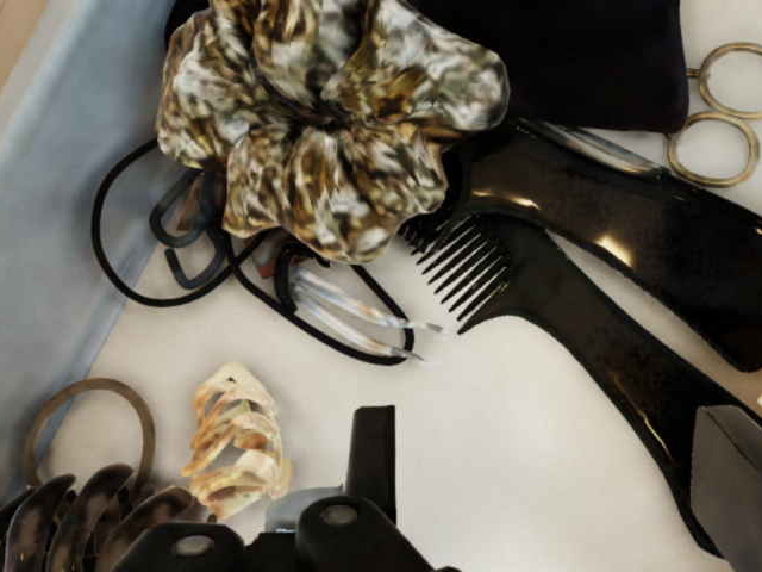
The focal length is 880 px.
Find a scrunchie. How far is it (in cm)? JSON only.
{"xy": [261, 92], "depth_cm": 27.3}
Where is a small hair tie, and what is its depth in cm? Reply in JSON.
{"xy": [206, 211], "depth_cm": 32.8}
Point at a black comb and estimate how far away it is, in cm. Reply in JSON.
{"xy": [689, 249], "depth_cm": 27.0}
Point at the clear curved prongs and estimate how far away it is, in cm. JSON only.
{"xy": [312, 283], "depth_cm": 31.7}
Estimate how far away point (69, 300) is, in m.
0.335
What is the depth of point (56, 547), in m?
0.293
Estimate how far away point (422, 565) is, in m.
0.103
